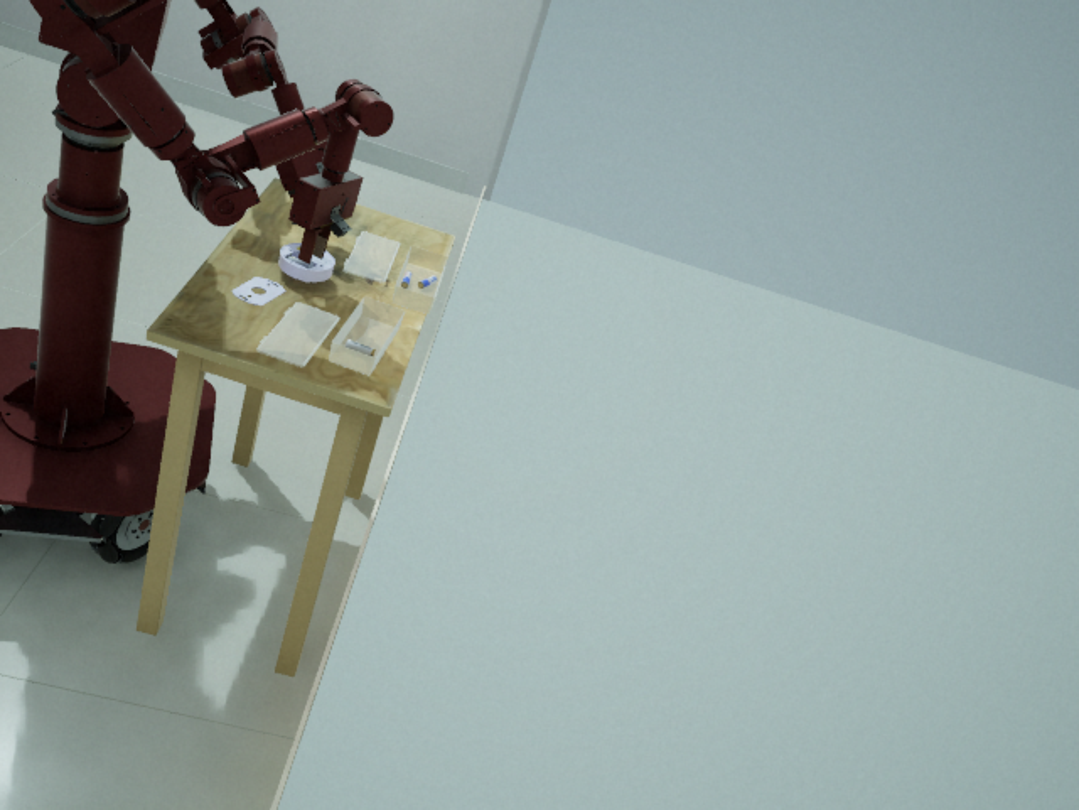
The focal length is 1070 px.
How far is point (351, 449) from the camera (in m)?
1.780
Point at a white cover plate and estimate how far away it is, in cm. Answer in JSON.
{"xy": [255, 284], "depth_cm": 185.6}
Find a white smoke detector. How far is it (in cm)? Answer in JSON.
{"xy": [292, 248], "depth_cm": 192.2}
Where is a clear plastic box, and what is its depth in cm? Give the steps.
Pixel: (383, 321)
Edge pixels: (345, 322), (387, 348)
Apparent size = sqrt((387 - 345)^2 + (348 - 322)^2) = 49 px
Physical size ≈ 8.7 cm
Depth = focal length * physical size / apparent size = 1070 * 8.7 / 49 = 190.0 cm
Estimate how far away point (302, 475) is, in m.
2.576
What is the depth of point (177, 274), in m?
3.133
